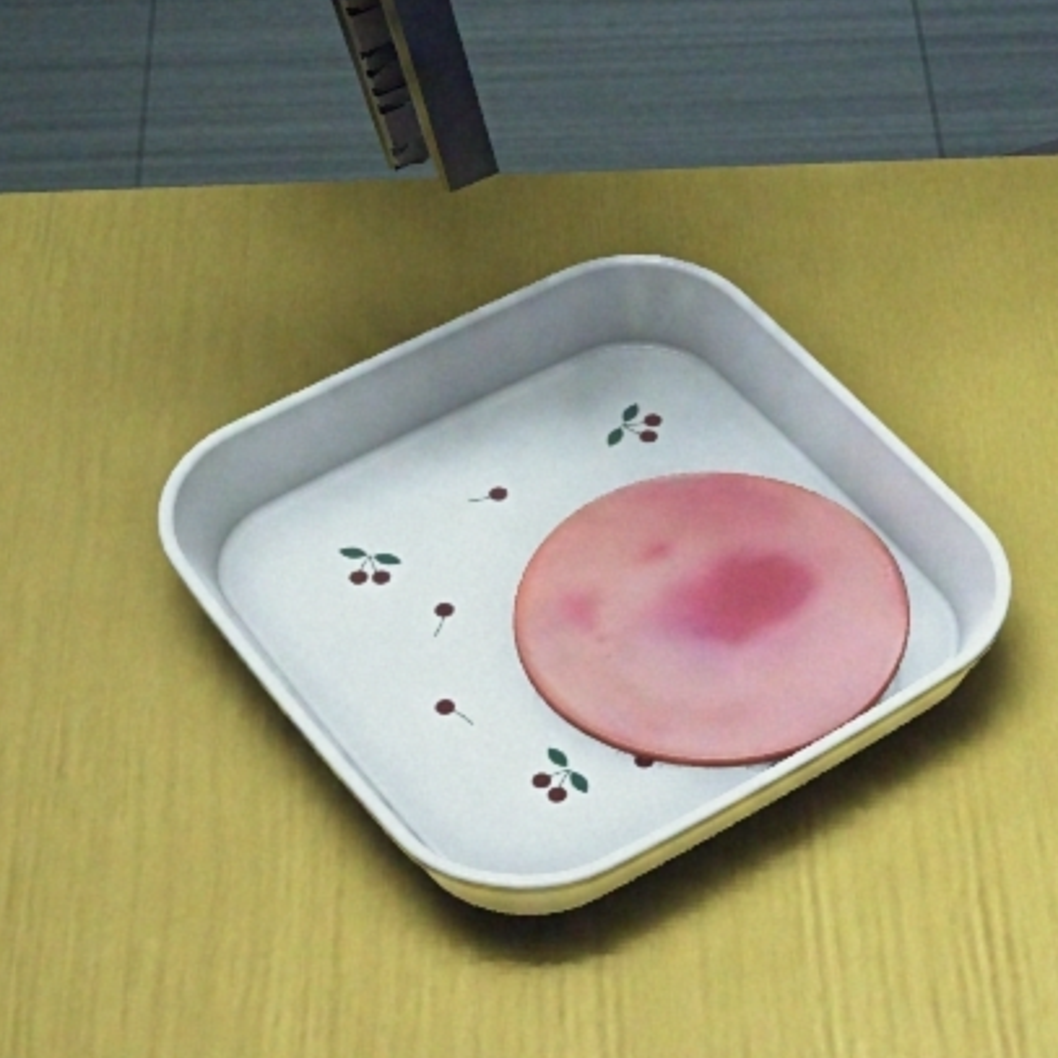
Q1. width check, the white square tray vs 20 centimetres: is it wider
A1. nope

Q2. So how far is the pink ham slice @ [736, 674] from the white square tray @ [378, 588]? I need it in cm. Roughly is fine.
A2. 8 centimetres

Q3. what is distance of the pink ham slice to the camera
I need it in cm. Roughly is fine.
A3. 63 centimetres

Q4. Looking at this photo, what's the depth of the white square tray? I need it in cm. Roughly is fine.
A4. 65 centimetres

